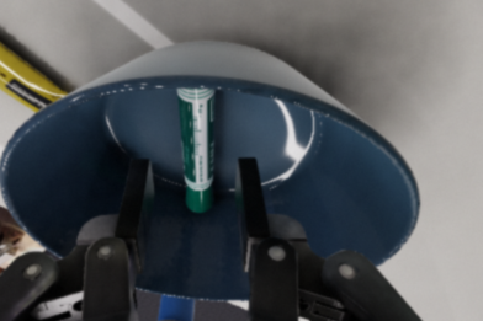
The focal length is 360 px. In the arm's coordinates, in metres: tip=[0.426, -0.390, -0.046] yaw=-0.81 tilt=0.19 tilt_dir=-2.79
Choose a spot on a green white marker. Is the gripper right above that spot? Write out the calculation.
Green white marker: pixel (197, 172)
Spot straight below the gripper: (200, 119)
Gap right in the picture ≈ -0.001 m
Gap up in the picture ≈ -0.043 m
Picture right, in the arm's axes = (cos(yaw), sin(yaw)) = (cos(-0.81), sin(-0.81)) = (0.689, -0.724)
Picture up, in the arm's axes = (-sin(yaw), cos(yaw)) = (0.724, 0.689)
Move = gap right * picture right + gap up * picture up = -0.001 * (0.689, -0.724) + (-0.043) * (0.724, 0.689) = (-0.032, -0.029) m
New position = tip + move = (0.426, -0.390) + (-0.032, -0.029) = (0.394, -0.419) m
Distance to move = sqrt((-0.032)^2 + (-0.029)^2) = 0.043 m
Lined up (within 0.02 m)? 0.043 >= 0.02, so no
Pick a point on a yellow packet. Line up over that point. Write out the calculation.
Yellow packet: pixel (40, 92)
Spot straight below the gripper: (200, 119)
Gap right in the picture ≈ -0.086 m
Gap up in the picture ≈ -0.005 m (measured parallel to the ground, though from here the point appears above the landing spot)
Picture right, in the arm's axes = (cos(yaw), sin(yaw)) = (cos(-0.81), sin(-0.81)) = (0.689, -0.724)
Picture up, in the arm's axes = (-sin(yaw), cos(yaw)) = (0.724, 0.689)
Move = gap right * picture right + gap up * picture up = -0.086 * (0.689, -0.724) + (-0.005) * (0.724, 0.689) = (-0.063, 0.059) m
New position = tip + move = (0.426, -0.390) + (-0.063, 0.059) = (0.363, -0.331) m
Distance to move = sqrt((-0.063)^2 + 0.059^2) = 0.086 m
Lined up already (within 0.02 m)? 0.086 >= 0.02, so no
